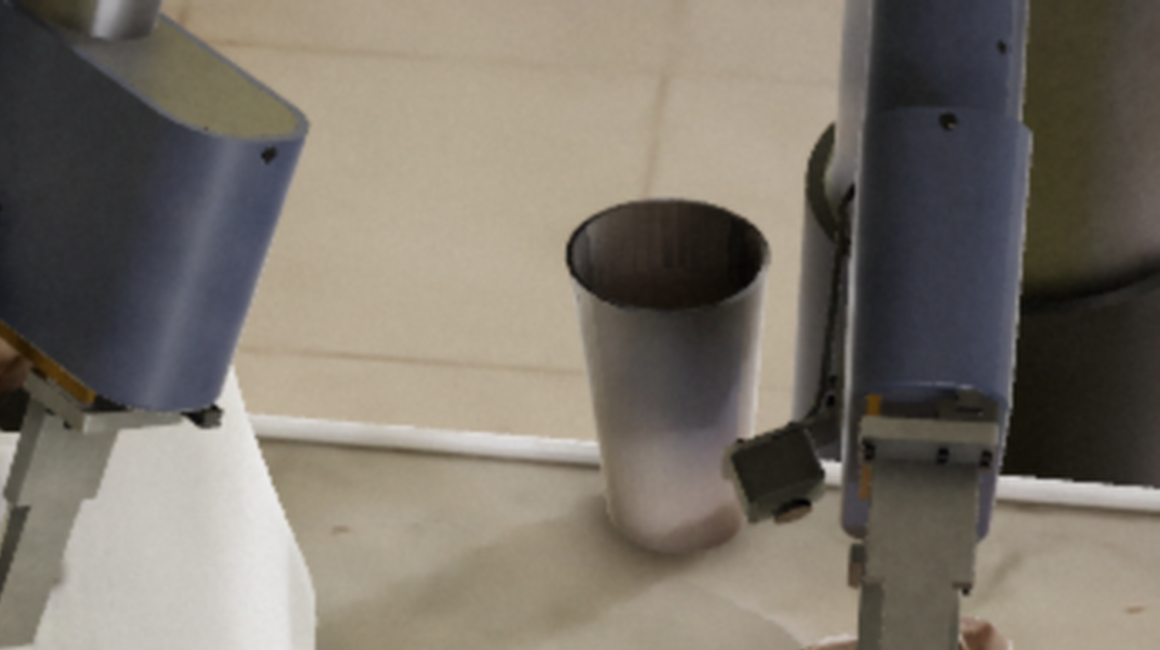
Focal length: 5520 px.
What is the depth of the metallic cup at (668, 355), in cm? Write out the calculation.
True span ≈ 11.7 cm
Endpoints: (668, 198), (668, 552)
Span in the image = 552 - 198 = 354 px
Distance from the camera = focal length · true span / span in the image = 5520 · 11.7 / 354 = 182.4 cm
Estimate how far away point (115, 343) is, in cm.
147.6
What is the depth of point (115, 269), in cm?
147.0
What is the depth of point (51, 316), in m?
1.49
